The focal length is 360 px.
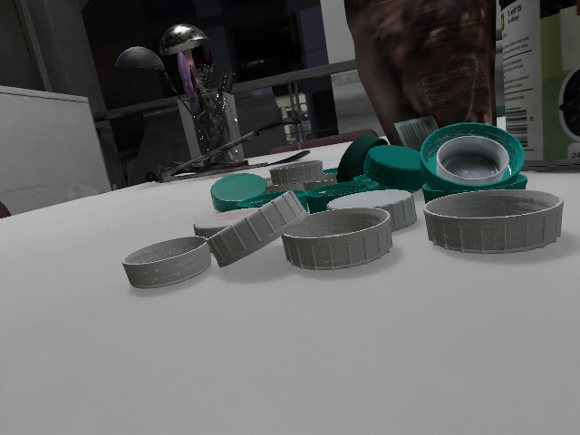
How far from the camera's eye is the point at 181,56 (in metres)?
0.843

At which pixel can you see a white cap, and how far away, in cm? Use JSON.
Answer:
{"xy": [501, 217], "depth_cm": 10.3}

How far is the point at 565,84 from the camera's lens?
0.196m

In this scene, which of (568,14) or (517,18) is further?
(517,18)

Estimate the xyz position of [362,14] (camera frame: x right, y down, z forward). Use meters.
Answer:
(0.072, -0.202, 0.362)

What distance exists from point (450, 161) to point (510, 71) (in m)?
0.105

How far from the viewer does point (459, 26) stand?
1.184 feet

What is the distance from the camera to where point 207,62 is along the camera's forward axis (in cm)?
71.3

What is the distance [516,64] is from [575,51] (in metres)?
0.030

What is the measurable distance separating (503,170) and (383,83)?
0.278 m

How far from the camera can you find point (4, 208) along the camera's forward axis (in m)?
1.054

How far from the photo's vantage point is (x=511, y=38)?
216 millimetres

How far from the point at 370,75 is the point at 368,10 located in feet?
0.211

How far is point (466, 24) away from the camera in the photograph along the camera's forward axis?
360 millimetres

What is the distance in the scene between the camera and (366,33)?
0.377 m

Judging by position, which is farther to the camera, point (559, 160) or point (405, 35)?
point (405, 35)

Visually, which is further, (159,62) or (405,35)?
(159,62)

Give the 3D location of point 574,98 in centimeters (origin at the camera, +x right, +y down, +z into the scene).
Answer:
(15.3, -6.4, 19.5)
